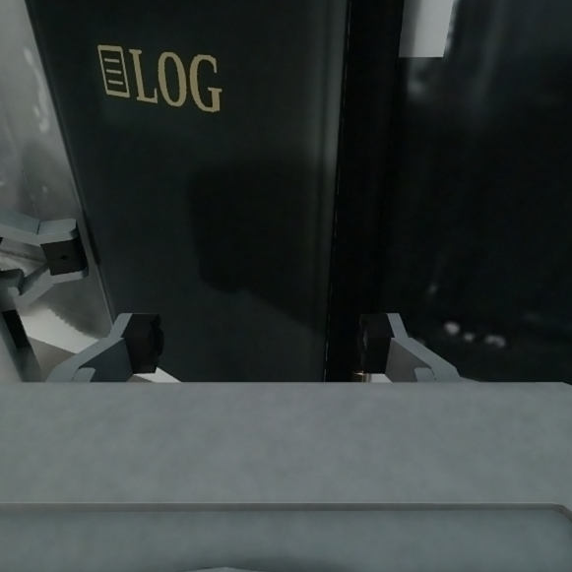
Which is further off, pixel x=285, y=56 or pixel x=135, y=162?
pixel x=135, y=162
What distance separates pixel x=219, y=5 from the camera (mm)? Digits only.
133
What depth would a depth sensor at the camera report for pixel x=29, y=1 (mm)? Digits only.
187
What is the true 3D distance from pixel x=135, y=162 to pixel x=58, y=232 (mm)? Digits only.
69
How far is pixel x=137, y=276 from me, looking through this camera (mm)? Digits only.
232
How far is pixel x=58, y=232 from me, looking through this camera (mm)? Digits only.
228
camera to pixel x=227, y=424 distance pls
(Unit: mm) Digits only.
113
